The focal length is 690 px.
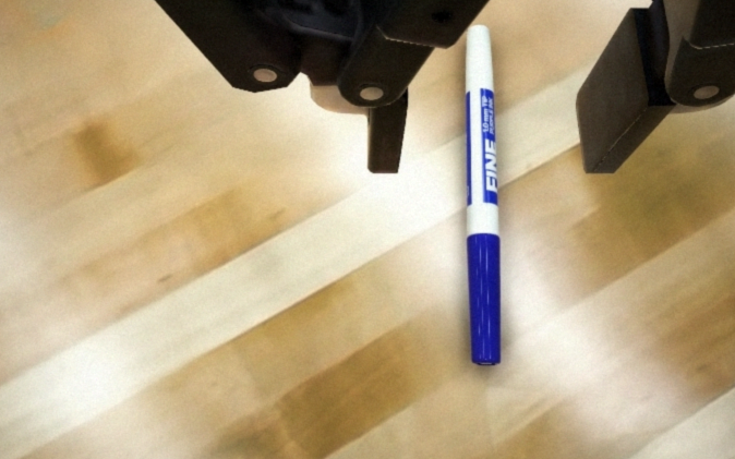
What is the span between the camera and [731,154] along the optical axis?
10.87 inches

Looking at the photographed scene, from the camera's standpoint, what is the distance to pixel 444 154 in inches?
10.76

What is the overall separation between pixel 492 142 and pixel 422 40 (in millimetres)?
170

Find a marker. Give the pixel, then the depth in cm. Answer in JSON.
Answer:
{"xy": [484, 196], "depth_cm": 25.5}

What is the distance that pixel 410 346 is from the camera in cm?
25.1

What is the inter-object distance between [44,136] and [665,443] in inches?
10.20

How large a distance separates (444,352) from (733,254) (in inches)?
4.58

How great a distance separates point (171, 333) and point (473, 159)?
5.08 inches

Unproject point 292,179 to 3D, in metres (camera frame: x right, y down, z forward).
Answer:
(-0.029, -0.020, 0.269)

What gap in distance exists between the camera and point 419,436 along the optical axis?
0.792 feet

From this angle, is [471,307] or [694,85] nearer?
[694,85]

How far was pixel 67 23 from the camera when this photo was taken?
11.30 inches

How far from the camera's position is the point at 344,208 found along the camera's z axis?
266mm

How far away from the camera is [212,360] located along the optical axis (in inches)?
9.74

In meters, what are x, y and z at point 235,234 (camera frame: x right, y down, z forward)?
(-0.050, 0.002, 0.261)

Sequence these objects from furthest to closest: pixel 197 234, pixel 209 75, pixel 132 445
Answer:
pixel 209 75 > pixel 197 234 > pixel 132 445

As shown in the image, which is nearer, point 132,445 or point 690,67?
point 690,67

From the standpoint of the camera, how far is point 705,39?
3.93 inches
